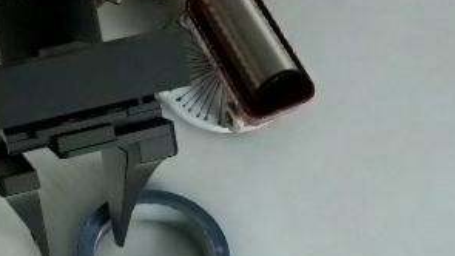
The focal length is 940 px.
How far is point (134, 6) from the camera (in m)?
0.68
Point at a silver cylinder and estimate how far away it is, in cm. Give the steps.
Position in the image: (269, 53)
Edges: (227, 53), (271, 28)
Apparent size = √((271 - 227)² + (53 - 28)²) = 51 px
Real size ≈ 3.2 cm
Distance from the camera = focal length × real size / apparent size = 940 × 3.2 / 51 = 59.0 cm
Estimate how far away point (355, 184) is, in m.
0.63
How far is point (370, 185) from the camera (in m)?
0.63
